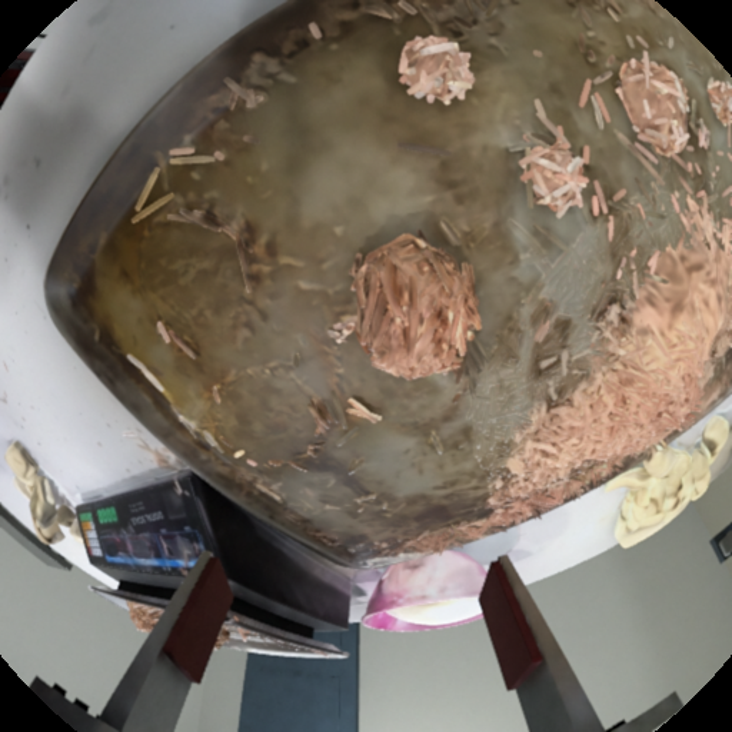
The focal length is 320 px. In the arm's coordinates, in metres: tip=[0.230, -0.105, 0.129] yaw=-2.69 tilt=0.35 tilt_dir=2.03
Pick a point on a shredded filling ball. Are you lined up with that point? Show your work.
Shredded filling ball: pixel (429, 313)
Where the gripper would land: (358, 377)
Offset right in the picture ≈ 0.032 m
Offset up in the picture ≈ 0.058 m
Picture right, in the arm's axes = (cos(yaw), sin(yaw)) = (cos(-2.69), sin(-2.69)) = (-0.900, -0.436)
Picture up, in the arm's axes = (-sin(yaw), cos(yaw)) = (0.436, -0.900)
Move = offset right · picture right + offset up · picture up = 0.032 · (-0.900, -0.436) + 0.058 · (0.436, -0.900) = (-0.004, -0.066) m
New position = tip + move = (0.230, -0.105) + (-0.004, -0.066) = (0.226, -0.171) m
Distance to move = √((-0.004)² + (-0.066)²) = 0.066 m
Lined up (within 0.02 m)? 0.066 ≥ 0.02, so no
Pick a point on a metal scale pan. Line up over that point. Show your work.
Metal scale pan: pixel (275, 638)
Where the gripper would land: (358, 377)
Offset right in the picture ≈ -0.081 m
Offset up in the picture ≈ -0.218 m
Picture right, in the arm's axes = (cos(yaw), sin(yaw)) = (cos(-2.69), sin(-2.69)) = (-0.900, -0.436)
Picture up, in the arm's axes = (-sin(yaw), cos(yaw)) = (0.436, -0.900)
Move = offset right · picture right + offset up · picture up = -0.081 · (-0.900, -0.436) + (-0.218) · (0.436, -0.900) = (-0.022, 0.232) m
New position = tip + move = (0.230, -0.105) + (-0.022, 0.232) = (0.208, 0.127) m
Distance to move = √((-0.022)² + 0.232²) = 0.233 m
Lined up to begin with (within 0.02 m)? 0.233 ≥ 0.02, so no
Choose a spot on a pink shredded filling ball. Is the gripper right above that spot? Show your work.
Pink shredded filling ball: pixel (548, 173)
Where the gripper would land: (358, 377)
Offset right in the picture ≈ 0.091 m
Offset up in the picture ≈ 0.127 m
Picture right, in the arm's axes = (cos(yaw), sin(yaw)) = (cos(-2.69), sin(-2.69)) = (-0.900, -0.436)
Picture up, in the arm's axes = (-sin(yaw), cos(yaw)) = (0.436, -0.900)
Move = offset right · picture right + offset up · picture up = 0.091 · (-0.900, -0.436) + 0.127 · (0.436, -0.900) = (-0.027, -0.154) m
New position = tip + move = (0.230, -0.105) + (-0.027, -0.154) = (0.203, -0.259) m
Distance to move = √((-0.027)² + (-0.154)²) = 0.156 m
Lined up (within 0.02 m)? 0.156 ≥ 0.02, so no
